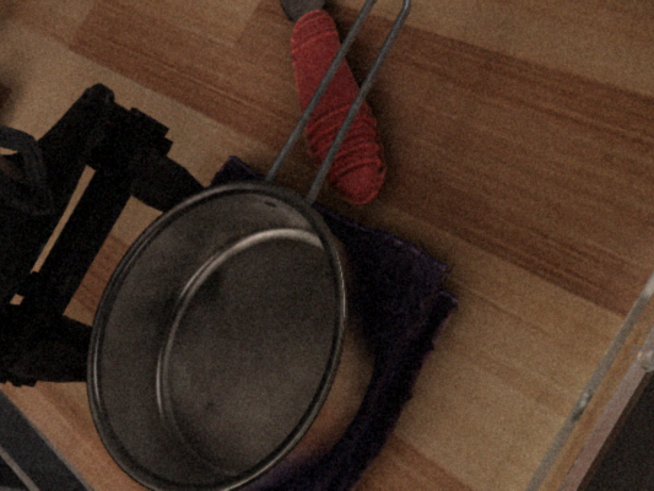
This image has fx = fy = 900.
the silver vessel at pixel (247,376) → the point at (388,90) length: 110 mm
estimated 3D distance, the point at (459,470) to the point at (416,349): 37 mm
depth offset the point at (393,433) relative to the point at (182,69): -112 mm
